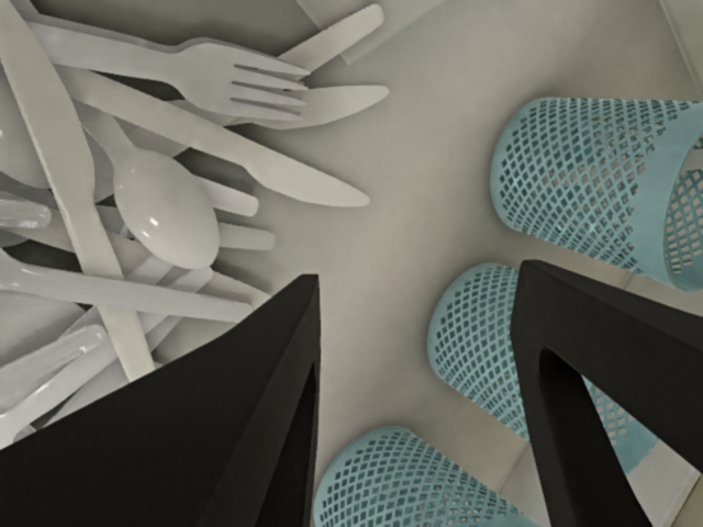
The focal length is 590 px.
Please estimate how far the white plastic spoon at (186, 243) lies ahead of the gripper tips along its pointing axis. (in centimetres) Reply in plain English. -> 12.5 cm from the fingertips.
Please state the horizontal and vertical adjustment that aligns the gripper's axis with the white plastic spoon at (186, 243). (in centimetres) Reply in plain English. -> You'd move 7.6 cm to the left and 6.0 cm down.
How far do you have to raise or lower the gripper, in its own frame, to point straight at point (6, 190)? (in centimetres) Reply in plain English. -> The TCP, moving up or down in the gripper frame to center on point (6, 190), needs to go 3.3 cm down.
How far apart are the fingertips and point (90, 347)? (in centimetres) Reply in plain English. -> Something like 17.2 cm.
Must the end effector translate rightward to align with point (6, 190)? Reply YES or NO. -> NO
